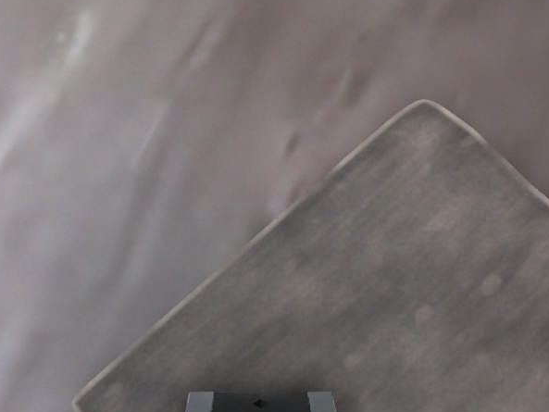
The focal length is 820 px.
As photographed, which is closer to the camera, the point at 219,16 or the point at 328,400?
the point at 328,400

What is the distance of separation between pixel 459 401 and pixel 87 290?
0.086 meters

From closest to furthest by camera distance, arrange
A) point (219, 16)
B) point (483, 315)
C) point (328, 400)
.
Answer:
point (328, 400) → point (483, 315) → point (219, 16)

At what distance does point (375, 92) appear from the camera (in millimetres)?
203

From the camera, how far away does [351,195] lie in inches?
7.52

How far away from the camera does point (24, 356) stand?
18.1 centimetres

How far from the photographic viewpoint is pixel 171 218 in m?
0.192

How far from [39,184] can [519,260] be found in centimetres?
11.4

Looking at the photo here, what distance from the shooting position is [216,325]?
181mm

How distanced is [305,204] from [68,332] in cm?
6.2

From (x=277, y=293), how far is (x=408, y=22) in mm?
79

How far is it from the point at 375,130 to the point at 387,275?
0.123 ft

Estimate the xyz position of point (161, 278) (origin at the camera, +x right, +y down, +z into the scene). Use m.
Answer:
(-0.026, 0.017, 0.187)

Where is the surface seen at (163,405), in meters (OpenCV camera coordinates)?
(-0.024, 0.043, 0.175)

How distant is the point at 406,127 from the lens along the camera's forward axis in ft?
0.647

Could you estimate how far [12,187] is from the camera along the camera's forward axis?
0.197m

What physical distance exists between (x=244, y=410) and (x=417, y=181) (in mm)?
70

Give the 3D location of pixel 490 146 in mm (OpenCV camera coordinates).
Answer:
(51, -14, 195)

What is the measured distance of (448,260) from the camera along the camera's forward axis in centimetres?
18.4

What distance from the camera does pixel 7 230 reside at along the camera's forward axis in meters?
0.192

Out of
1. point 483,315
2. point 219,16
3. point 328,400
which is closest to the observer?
point 328,400
